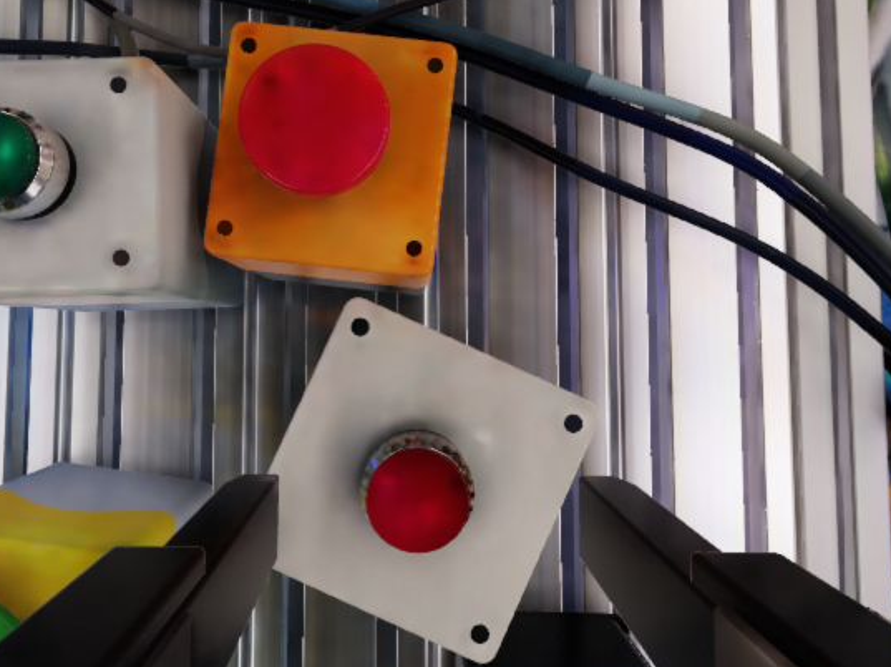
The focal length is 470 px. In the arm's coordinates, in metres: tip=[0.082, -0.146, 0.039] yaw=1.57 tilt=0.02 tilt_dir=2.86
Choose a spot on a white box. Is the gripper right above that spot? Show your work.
White box: at (427, 438)
Spot straight below the gripper: (422, 491)
Gap right in the image ≈ 0.001 m
Gap up in the image ≈ 0.011 m
Image right, in the arm's axes = (cos(yaw), sin(yaw)) = (cos(1.57), sin(1.57)) = (0.001, 1.000)
Image up, in the arm's axes = (-sin(yaw), cos(yaw)) = (-1.000, 0.001)
Move = gap right × image right + gap up × image up = 0.001 × (0.001, 1.000) + 0.011 × (-1.000, 0.001) = (-0.011, 0.001) m
Goal = tip + move = (0.082, -0.146) + (-0.011, 0.001) = (0.071, -0.145) m
Length of the move = √((-0.011)² + 0.001²) = 0.011 m
Lined up (within 0.02 m)? 0.011 < 0.02, so yes
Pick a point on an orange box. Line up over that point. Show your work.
Orange box: at (316, 185)
Spot straight below the gripper: (422, 491)
Gap right in the image ≈ -0.027 m
Gap up in the image ≈ 0.074 m
Image right, in the arm's axes = (cos(yaw), sin(yaw)) = (cos(1.57), sin(1.57)) = (0.001, 1.000)
Image up, in the arm's axes = (-sin(yaw), cos(yaw)) = (-1.000, 0.001)
Move = gap right × image right + gap up × image up = -0.027 × (0.001, 1.000) + 0.074 × (-1.000, 0.001) = (-0.074, -0.027) m
Goal = tip + move = (0.082, -0.146) + (-0.074, -0.027) = (0.008, -0.173) m
Length of the move = √((-0.074)² + (-0.027)²) = 0.079 m
Already lined up (within 0.02 m)? 0.079 ≥ 0.02, so no
